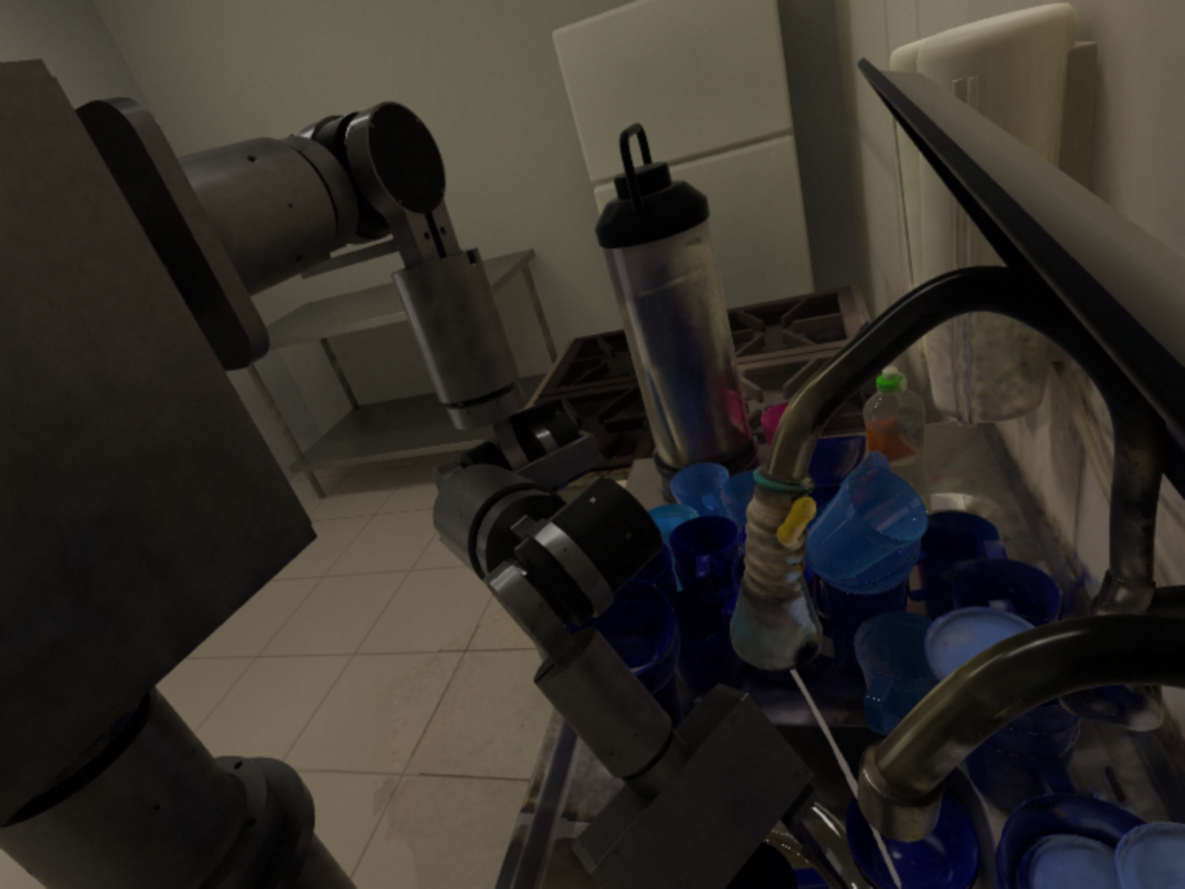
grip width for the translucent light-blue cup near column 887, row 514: 67 mm
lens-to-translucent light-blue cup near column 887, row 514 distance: 639 mm
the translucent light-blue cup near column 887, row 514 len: 112 mm
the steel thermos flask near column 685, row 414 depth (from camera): 945 mm
